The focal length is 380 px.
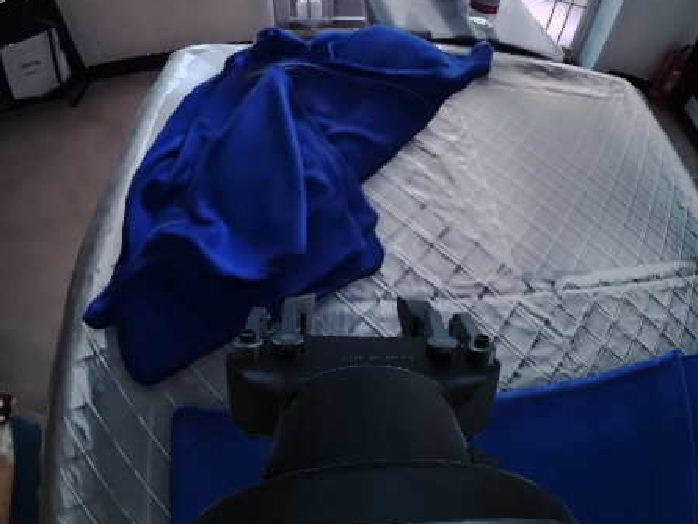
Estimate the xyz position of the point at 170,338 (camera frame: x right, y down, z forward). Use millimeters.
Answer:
(-160, 71, 310)

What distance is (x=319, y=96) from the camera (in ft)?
1.299

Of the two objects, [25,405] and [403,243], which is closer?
[403,243]

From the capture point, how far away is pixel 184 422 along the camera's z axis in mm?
279

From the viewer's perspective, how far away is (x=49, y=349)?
972mm

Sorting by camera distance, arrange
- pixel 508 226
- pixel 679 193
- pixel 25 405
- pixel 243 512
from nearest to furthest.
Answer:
pixel 243 512
pixel 508 226
pixel 679 193
pixel 25 405

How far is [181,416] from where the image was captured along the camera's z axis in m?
0.281

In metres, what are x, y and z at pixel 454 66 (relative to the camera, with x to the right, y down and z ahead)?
(0.159, -0.281, 0.485)

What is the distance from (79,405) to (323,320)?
0.831 feet

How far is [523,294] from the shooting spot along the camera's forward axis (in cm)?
35.7

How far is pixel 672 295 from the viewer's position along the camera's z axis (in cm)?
36.0

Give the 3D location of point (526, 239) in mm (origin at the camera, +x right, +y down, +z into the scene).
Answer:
(197, -22, 388)

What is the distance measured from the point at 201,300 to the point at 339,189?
170 mm

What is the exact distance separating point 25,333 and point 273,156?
1.311 metres

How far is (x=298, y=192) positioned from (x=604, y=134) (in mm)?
507

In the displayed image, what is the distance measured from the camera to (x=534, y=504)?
0.036 meters

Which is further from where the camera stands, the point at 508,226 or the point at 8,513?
the point at 8,513

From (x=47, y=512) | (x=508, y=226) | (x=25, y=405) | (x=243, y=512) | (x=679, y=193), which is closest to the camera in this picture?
(x=243, y=512)

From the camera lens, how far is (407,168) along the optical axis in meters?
0.426

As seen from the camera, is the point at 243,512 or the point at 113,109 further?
the point at 113,109

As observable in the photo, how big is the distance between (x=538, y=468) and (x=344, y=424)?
294mm

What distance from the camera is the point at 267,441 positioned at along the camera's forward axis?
0.915 ft

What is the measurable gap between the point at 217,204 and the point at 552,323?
0.349 metres
